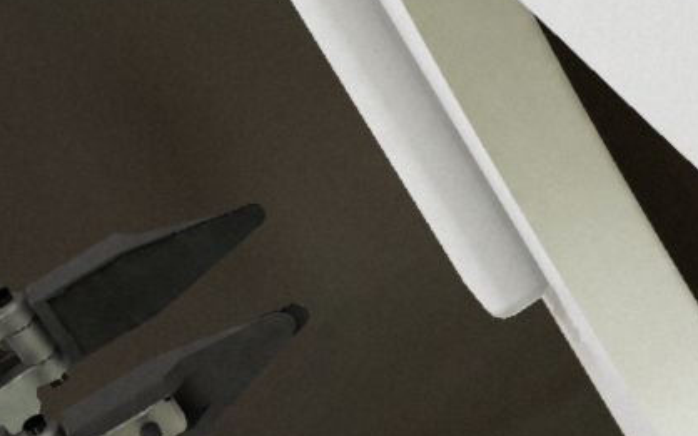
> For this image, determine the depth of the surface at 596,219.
about 30.3 inches
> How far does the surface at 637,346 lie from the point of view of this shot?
about 30.8 inches
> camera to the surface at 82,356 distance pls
about 33.0 inches
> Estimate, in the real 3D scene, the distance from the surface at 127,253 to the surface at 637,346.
about 5.2 inches
